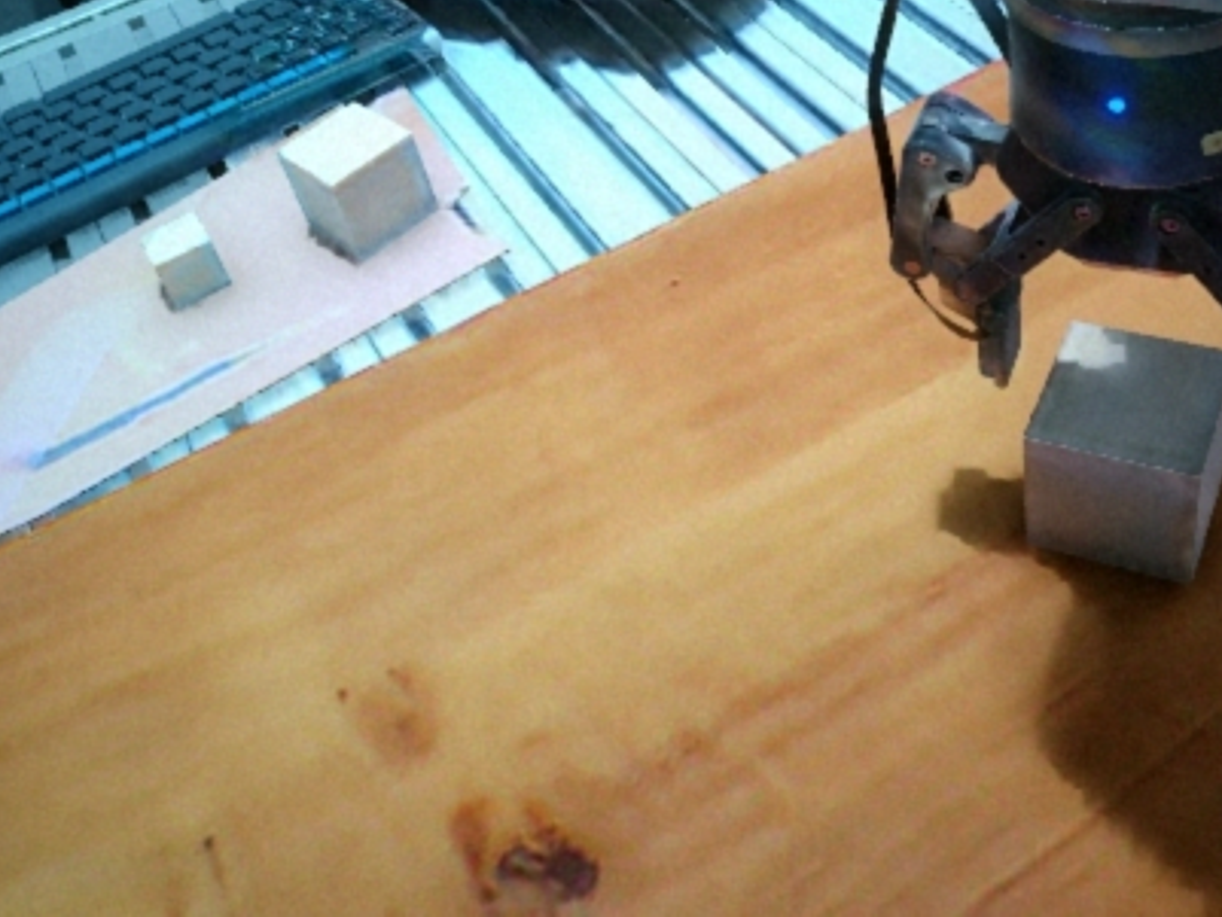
1. To pick up the tiny wooden cube at (181, 245), how wide is it across?
27 millimeters
2. Work out which of the dark keyboard and the wooden block at (367, 190) is closer to the camera.
the wooden block
3. For the tiny wooden cube at (181, 245) and the small block at (1162, 449), which is farther from the camera?
the tiny wooden cube
